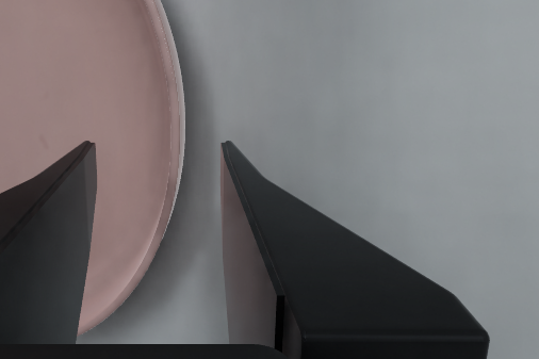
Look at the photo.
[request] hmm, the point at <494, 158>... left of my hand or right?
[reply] Right.
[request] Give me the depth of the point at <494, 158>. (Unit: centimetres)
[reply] ~15.4 centimeters.
